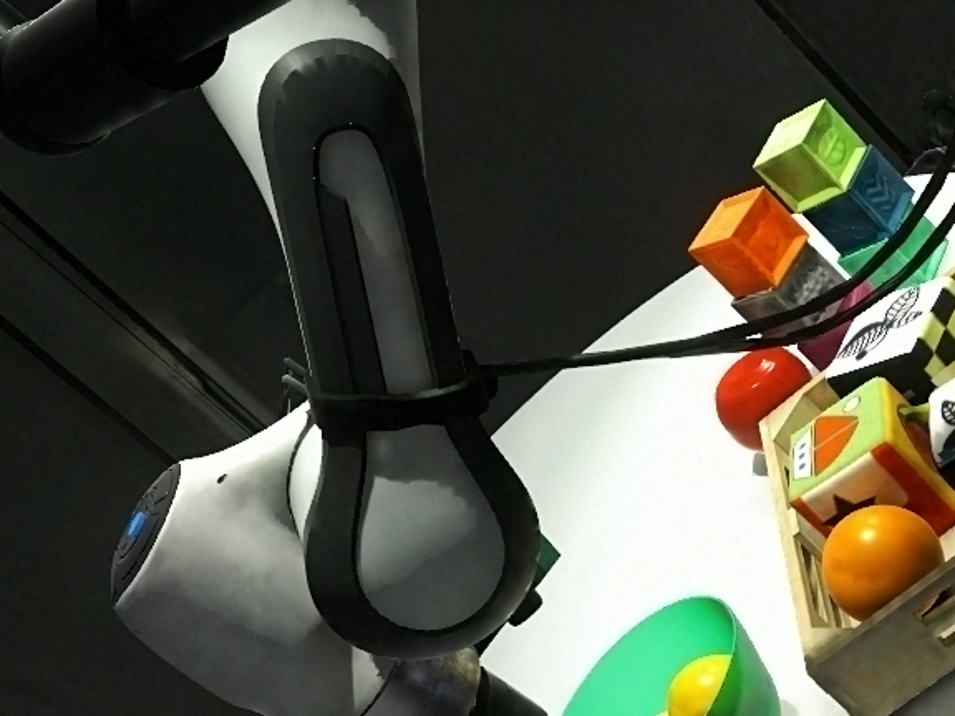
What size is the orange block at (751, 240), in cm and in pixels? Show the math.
Real size ~ 7.4 cm
Opposite edges: (714, 276), (785, 208)
Apparent size = sqrt((785 - 714)**2 + (276 - 208)**2) = 98 px
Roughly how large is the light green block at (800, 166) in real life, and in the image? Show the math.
Real size ~ 7.5 cm
Opposite edges: (774, 191), (847, 124)
Apparent size = sqrt((847 - 774)**2 + (191 - 124)**2) = 99 px
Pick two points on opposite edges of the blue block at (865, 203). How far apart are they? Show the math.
Real size ~ 7.5 cm
Opposite edges: (828, 241), (898, 172)
Apparent size = sqrt((898 - 828)**2 + (241 - 172)**2) = 98 px
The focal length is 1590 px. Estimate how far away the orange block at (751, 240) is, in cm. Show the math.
Depth = focal length * real size / apparent size = 1590 * 7.4 / 98 = 120.1 cm
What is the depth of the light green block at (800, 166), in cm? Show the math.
Depth = focal length * real size / apparent size = 1590 * 7.5 / 99 = 120.5 cm
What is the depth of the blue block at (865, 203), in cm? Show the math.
Depth = focal length * real size / apparent size = 1590 * 7.5 / 98 = 121.7 cm
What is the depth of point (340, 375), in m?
0.640
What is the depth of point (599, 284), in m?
2.305
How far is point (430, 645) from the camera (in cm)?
66.7
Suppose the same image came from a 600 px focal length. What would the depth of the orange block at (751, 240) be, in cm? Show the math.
Depth = focal length * real size / apparent size = 600 * 7.4 / 98 = 45.3 cm
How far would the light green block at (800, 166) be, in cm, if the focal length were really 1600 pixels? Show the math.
Depth = focal length * real size / apparent size = 1600 * 7.5 / 99 = 121.2 cm
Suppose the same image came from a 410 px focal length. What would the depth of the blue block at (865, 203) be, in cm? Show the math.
Depth = focal length * real size / apparent size = 410 * 7.5 / 98 = 31.4 cm
